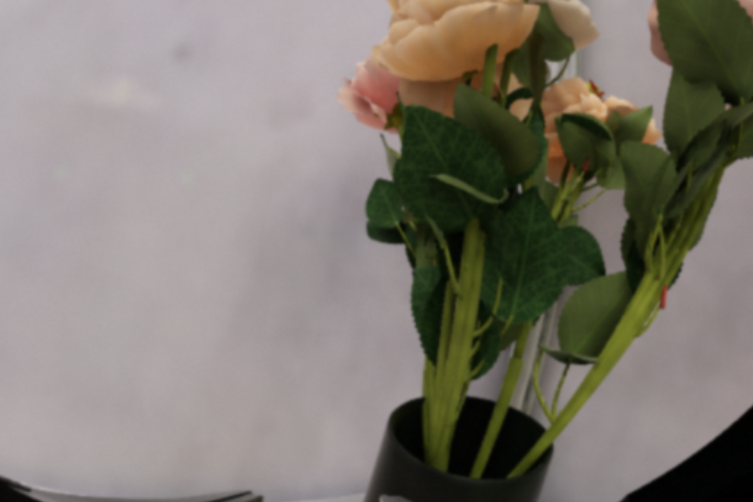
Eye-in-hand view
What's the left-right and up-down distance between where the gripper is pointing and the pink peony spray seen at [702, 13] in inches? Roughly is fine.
5 inches to the right / 5 inches up.
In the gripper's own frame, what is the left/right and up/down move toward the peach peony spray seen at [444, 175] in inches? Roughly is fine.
1 inch to the right / 3 inches up.
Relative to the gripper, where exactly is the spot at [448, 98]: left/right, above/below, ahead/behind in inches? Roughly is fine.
2 inches to the right / 4 inches up / 3 inches forward.
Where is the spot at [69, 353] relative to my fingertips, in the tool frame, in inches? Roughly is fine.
Shift 9 inches to the left, 3 inches down and 6 inches forward.
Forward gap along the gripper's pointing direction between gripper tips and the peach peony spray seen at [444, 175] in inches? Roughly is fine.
2 inches.
